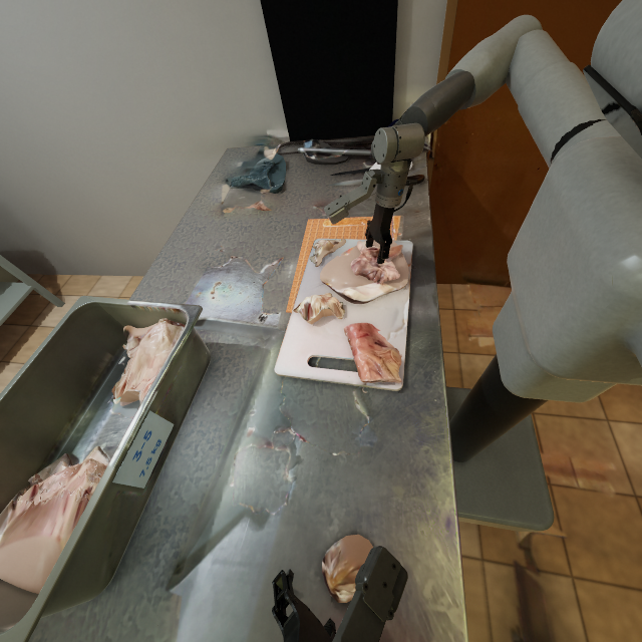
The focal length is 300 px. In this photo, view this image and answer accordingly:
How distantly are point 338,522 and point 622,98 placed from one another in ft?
2.020

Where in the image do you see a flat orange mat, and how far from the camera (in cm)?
(313, 231), 96.3 cm

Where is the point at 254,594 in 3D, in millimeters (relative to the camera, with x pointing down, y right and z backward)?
(430, -105, -473)

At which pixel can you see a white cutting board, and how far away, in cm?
(292, 355), 70.0 cm

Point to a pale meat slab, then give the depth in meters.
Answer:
[335,278], 0.797 meters

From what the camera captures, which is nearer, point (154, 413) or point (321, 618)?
point (321, 618)

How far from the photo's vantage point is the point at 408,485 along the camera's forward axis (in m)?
0.528

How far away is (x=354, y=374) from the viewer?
0.651 m

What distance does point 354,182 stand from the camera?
42.64 inches

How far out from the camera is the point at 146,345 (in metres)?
0.632

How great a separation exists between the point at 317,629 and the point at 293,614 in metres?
0.035

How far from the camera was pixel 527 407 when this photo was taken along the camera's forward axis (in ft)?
2.087

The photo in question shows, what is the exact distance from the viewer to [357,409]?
0.617 meters

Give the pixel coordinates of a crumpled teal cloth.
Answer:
(269, 169)

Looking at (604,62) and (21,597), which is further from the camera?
(21,597)

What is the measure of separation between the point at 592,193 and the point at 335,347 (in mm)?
495

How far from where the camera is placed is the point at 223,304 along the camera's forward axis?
839 mm

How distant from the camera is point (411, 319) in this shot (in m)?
0.723

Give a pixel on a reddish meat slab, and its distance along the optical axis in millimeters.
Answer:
[367, 347], 659 millimeters

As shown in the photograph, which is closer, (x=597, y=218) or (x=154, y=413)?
(x=597, y=218)

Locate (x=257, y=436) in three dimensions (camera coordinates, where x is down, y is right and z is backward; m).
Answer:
(0.237, -0.130, -0.614)

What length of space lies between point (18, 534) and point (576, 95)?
1.146m
